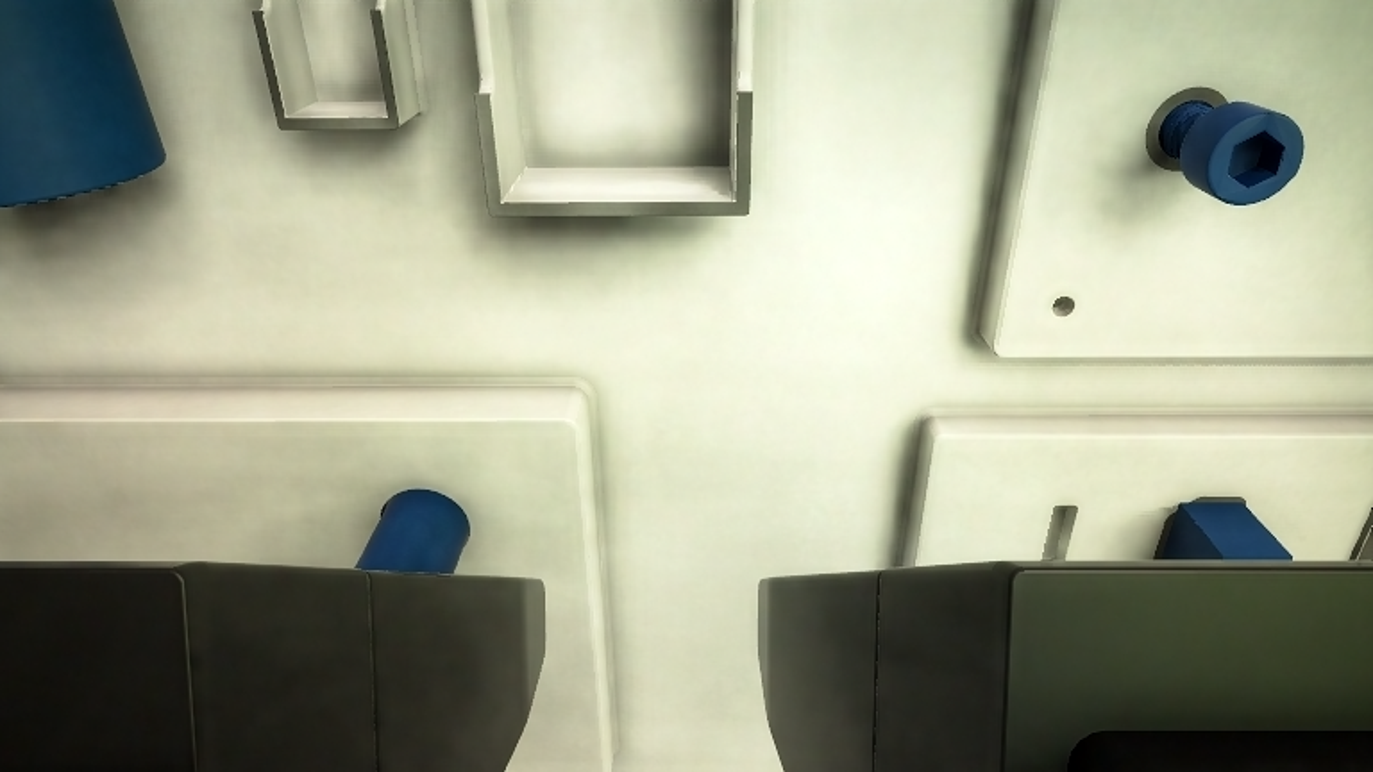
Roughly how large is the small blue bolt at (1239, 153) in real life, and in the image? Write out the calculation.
True size ≈ 2.1 cm
Opposite edges: (1160, 127), (1297, 172)
Size in pixels = sqrt((1297 - 1160)^2 + (172 - 127)^2) = 144 px
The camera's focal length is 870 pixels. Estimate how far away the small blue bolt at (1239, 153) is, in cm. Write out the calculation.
Depth = focal length * true size / size in pixels = 870 * 2.1 / 144 = 12.7 cm
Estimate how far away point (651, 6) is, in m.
0.13
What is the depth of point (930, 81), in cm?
13.8
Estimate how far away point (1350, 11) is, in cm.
12.5
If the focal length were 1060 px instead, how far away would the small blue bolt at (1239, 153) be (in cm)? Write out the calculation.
Depth = focal length * true size / size in pixels = 1060 * 2.1 / 144 = 15.5 cm
